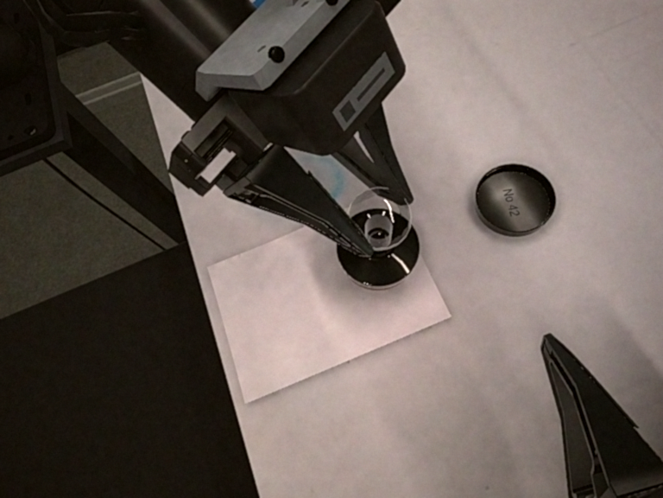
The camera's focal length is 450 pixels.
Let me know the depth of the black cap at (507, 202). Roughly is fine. 0.32 meters.
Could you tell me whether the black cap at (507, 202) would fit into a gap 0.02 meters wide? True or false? false
